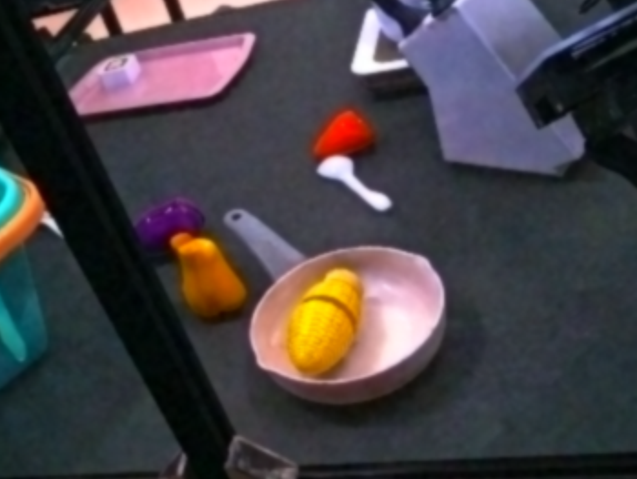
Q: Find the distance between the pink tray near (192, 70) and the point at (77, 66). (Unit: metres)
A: 0.214 m
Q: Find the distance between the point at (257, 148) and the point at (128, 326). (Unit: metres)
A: 0.412 m
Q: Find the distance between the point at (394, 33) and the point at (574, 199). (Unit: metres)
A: 0.257 m
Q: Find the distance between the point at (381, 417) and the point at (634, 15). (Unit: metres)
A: 0.242 m
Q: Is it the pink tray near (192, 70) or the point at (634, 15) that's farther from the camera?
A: the pink tray near (192, 70)
